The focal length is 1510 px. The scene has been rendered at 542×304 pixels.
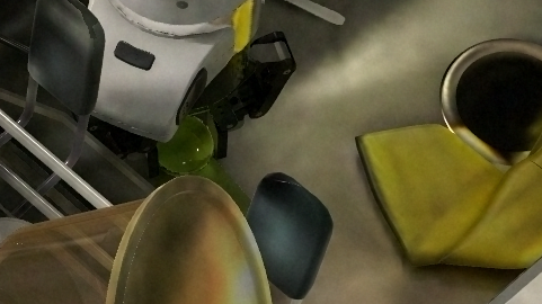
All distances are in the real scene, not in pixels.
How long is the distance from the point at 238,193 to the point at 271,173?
0.400 meters

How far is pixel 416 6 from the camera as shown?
3.478ft

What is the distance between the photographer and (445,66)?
1.038 metres

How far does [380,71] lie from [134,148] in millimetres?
195

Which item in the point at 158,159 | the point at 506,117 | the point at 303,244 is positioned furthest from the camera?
the point at 506,117

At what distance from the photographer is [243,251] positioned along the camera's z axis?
52.9 cm

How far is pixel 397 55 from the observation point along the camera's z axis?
40.95 inches

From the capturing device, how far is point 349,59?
1.037 m

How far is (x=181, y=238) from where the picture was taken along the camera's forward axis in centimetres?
48.7

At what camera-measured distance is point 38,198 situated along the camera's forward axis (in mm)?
628

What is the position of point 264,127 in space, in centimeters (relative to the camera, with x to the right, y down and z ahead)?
(-0.5, -1.6, 100.9)

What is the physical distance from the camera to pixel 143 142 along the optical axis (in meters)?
0.923

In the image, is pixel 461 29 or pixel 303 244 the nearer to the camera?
pixel 303 244

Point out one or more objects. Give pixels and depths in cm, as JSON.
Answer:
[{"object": "yellow rubber glove", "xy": [412, 193], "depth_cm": 97.8}]

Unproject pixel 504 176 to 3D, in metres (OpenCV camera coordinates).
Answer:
(0.152, 0.016, 0.986)

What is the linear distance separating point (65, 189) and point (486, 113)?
405 mm

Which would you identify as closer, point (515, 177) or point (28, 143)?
point (28, 143)

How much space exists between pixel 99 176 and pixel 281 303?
0.888 feet
